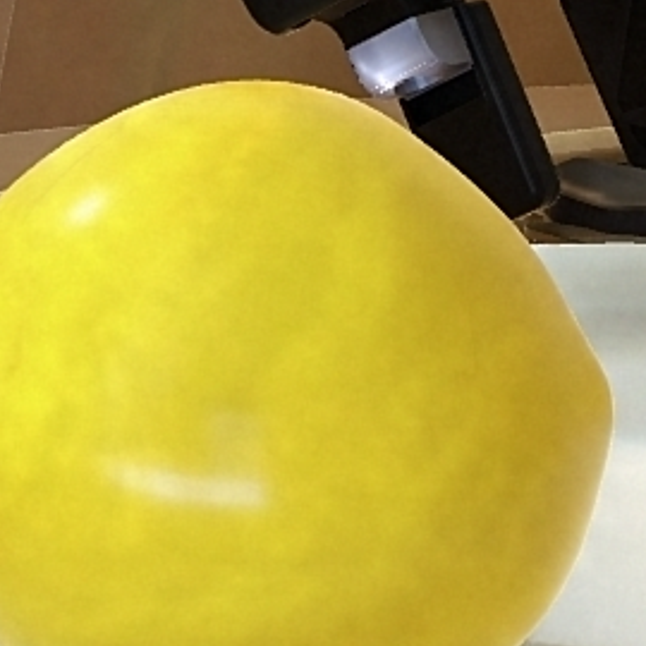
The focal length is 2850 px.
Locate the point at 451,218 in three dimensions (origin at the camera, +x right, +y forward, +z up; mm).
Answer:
(13, 300, 11)

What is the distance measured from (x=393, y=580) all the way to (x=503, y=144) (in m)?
0.211

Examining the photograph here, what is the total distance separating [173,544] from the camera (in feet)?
0.929

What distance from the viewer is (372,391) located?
0.930 ft

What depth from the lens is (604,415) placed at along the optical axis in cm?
30.7

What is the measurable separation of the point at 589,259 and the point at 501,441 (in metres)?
0.159

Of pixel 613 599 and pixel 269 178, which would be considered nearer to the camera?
pixel 269 178

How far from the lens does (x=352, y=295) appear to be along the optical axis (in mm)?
287

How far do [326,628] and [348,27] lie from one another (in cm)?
21.5

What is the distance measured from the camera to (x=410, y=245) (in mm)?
293

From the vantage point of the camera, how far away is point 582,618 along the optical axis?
0.349m

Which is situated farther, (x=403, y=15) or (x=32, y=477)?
(x=403, y=15)

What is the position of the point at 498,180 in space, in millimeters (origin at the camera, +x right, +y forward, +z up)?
(30, 490, 25)

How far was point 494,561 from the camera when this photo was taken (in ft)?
0.956

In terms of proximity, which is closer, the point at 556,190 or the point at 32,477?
the point at 32,477

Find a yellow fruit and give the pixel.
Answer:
(302, 419)

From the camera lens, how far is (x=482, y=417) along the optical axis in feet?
0.947
